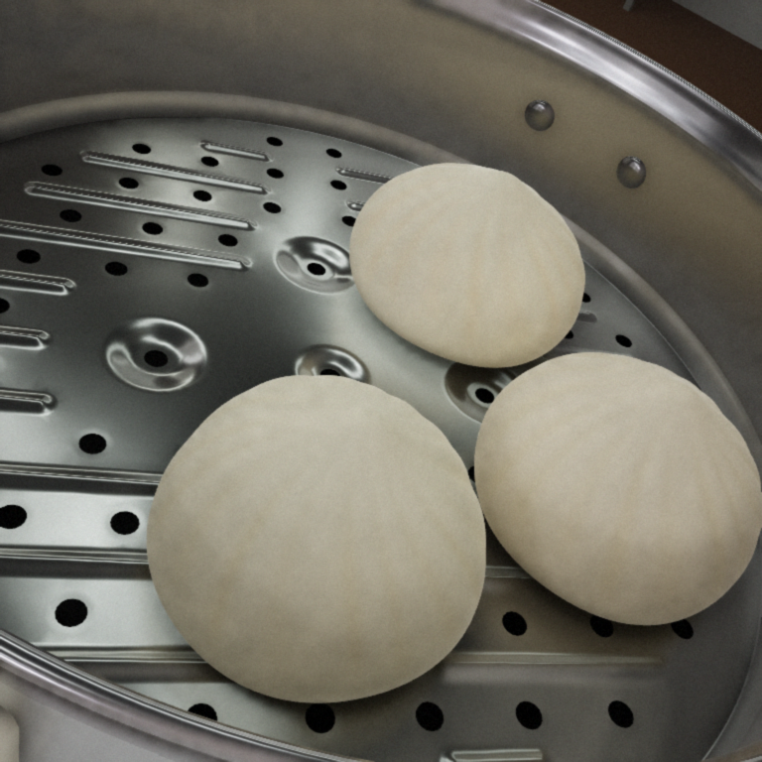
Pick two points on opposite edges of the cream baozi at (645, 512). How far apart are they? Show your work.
True span ≈ 7.7 cm
Edge pixels: (513, 380), (725, 592)
Span in pixels = √((725 − 513)² + (592 − 380)²) = 300 px
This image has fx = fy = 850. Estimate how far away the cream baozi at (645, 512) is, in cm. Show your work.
Depth = focal length × true span ÷ span in pixels = 850 × 7.7 ÷ 300 = 21.8 cm
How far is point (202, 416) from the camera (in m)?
0.232
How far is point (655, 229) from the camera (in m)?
0.325
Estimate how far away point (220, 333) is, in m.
0.257
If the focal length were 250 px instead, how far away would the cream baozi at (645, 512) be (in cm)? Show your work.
Depth = focal length × true span ÷ span in pixels = 250 × 7.7 ÷ 300 = 6.4 cm
